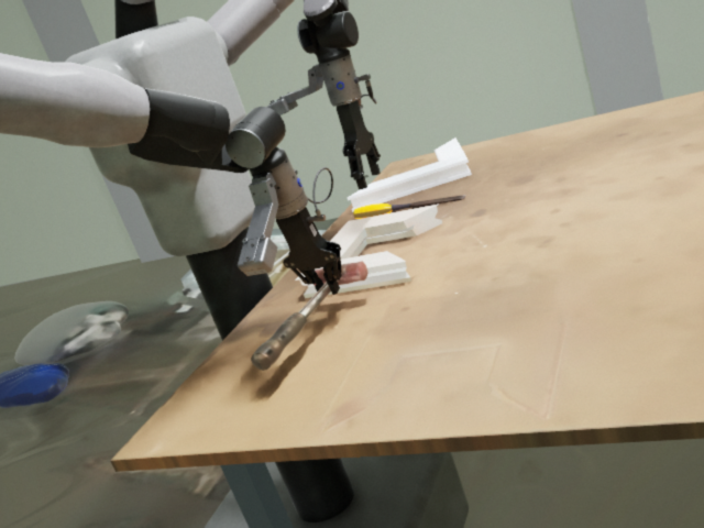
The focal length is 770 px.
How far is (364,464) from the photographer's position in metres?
1.737

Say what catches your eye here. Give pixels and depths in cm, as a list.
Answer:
- mallet (296,325): 107.6 cm
- yellow handled chisel (380,210): 159.7 cm

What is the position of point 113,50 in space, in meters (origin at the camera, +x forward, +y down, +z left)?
(1.217, -0.335, 0.373)

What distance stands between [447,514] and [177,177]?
912 mm

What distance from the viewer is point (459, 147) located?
1.773m

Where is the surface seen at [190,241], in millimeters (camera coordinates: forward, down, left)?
(1365, -40, 284)

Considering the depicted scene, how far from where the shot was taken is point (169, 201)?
1.342 metres

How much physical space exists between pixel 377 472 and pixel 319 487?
171mm

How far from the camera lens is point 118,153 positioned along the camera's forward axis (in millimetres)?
1287

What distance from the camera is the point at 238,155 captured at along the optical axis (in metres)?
1.052

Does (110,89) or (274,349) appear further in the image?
(274,349)

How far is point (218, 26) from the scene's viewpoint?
149.0 centimetres

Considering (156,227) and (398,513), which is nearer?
(156,227)

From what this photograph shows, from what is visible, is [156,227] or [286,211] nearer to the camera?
[286,211]

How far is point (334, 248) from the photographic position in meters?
1.145

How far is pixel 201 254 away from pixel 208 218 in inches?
3.61

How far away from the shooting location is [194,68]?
130.7 cm

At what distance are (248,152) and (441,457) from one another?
3.028 ft
